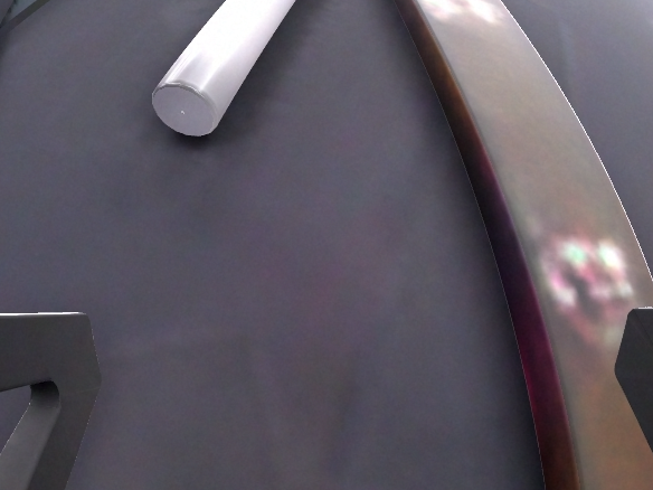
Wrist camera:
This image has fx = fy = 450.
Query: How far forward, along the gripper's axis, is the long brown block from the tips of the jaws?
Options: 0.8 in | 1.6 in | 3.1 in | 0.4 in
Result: 1.6 in
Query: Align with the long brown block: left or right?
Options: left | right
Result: right
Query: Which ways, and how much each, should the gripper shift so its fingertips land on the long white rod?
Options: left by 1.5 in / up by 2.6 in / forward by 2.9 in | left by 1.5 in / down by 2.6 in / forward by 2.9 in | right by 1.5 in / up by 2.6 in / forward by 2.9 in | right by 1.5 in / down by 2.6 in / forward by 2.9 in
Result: left by 1.5 in / up by 2.6 in / forward by 2.9 in
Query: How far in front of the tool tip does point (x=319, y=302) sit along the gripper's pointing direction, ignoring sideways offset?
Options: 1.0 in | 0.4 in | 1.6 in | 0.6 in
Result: 1.6 in
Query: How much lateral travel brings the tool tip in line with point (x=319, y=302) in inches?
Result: Left by 0.4 in
